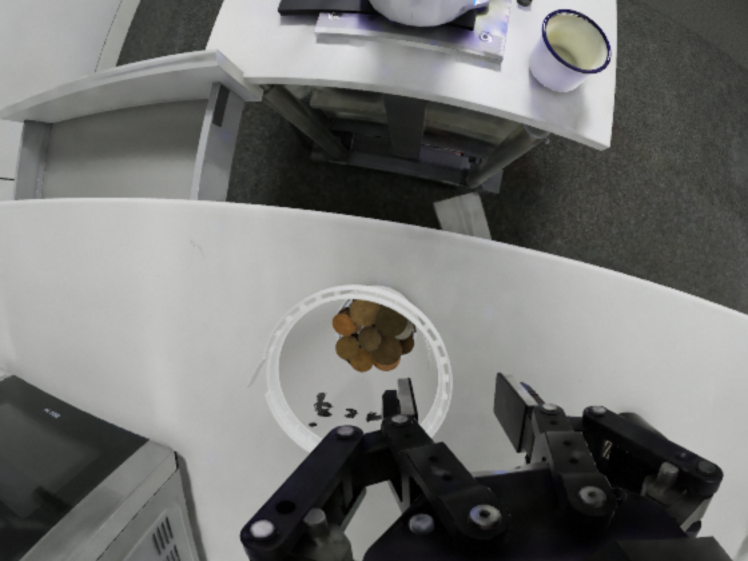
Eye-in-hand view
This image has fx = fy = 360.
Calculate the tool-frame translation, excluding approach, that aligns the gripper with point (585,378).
0.163 m to the right; 0.057 m down
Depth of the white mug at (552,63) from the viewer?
0.327 m
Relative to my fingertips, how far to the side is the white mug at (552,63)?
0.166 m to the right
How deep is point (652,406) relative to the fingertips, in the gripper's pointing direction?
0.129 m
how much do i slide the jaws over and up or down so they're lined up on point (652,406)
0.261 m to the right; 0.095 m down
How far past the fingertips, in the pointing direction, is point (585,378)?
0.136 m
